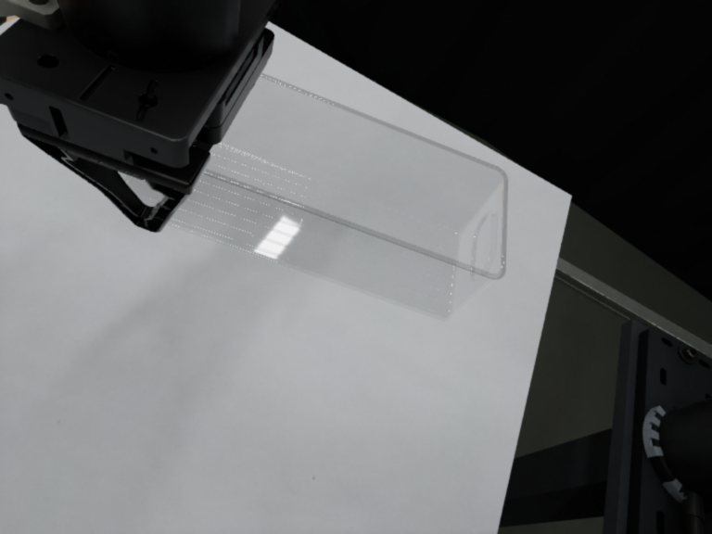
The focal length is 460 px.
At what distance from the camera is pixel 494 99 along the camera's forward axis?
1.505m

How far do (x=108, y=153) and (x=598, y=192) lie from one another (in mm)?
1636

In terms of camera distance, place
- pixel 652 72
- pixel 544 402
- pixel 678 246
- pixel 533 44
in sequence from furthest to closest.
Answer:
1. pixel 678 246
2. pixel 533 44
3. pixel 652 72
4. pixel 544 402

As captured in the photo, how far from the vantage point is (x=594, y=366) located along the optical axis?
1236 mm

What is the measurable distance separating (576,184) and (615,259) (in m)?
0.277

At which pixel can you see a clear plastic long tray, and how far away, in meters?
(371, 224), 0.368 meters

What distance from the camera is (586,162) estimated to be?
1.472 meters

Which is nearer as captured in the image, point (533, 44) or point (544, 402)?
point (544, 402)

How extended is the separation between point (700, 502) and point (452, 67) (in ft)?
4.666

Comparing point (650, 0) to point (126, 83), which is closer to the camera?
point (126, 83)

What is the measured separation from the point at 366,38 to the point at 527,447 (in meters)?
1.302

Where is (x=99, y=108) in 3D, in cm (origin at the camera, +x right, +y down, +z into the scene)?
(-7.7, -4.8, 13.8)

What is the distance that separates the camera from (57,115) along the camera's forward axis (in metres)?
0.145

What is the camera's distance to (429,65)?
1.495m

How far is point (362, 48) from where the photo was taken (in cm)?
153.9

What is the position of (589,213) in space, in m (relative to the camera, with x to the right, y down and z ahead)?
(0.800, -0.183, 1.575)

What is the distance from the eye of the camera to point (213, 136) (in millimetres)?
173

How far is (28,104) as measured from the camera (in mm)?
140
